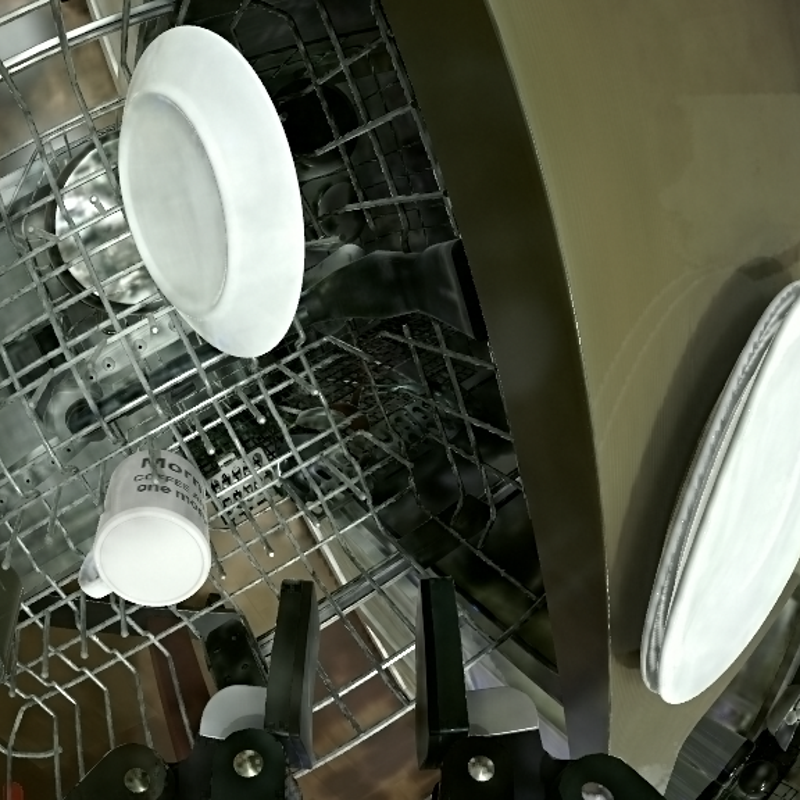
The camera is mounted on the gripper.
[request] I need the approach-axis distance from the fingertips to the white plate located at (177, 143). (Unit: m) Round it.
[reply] Around 0.19 metres.
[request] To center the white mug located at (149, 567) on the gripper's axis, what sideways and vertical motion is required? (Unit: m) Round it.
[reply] 0.15 metres to the left, then 0.16 metres down.
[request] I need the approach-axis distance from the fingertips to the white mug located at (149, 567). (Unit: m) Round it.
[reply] Around 0.14 metres.
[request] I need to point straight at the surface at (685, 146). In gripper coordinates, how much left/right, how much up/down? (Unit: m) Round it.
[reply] 0.10 metres to the right, then 0.10 metres up.
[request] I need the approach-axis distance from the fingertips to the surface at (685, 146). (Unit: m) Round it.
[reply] Around 0.08 metres.
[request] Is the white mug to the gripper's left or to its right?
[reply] Left.
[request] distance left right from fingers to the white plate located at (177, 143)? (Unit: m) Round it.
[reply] 0.10 metres to the left.
